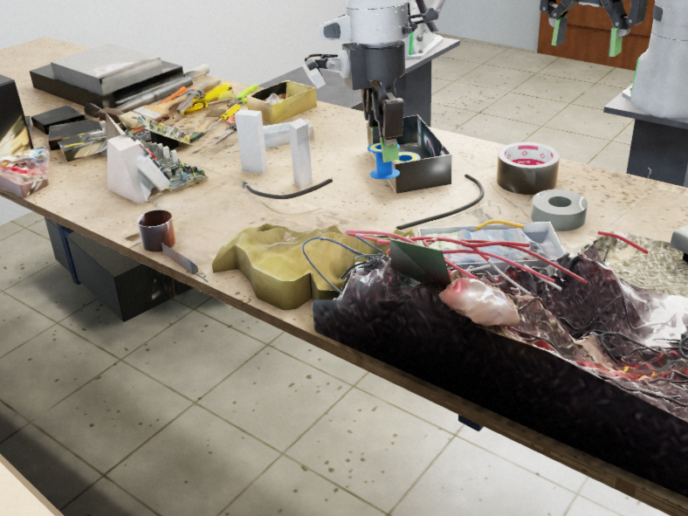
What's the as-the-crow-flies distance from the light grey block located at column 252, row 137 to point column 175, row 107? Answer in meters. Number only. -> 0.41
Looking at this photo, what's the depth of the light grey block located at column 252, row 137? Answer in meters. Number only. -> 1.34
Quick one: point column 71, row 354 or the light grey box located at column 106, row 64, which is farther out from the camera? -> point column 71, row 354
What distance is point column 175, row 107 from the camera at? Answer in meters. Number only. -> 1.67
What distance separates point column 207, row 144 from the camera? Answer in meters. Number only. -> 1.49
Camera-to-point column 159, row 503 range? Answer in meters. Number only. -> 1.75
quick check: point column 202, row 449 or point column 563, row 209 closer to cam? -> point column 563, row 209
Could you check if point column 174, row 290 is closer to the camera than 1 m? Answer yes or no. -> no
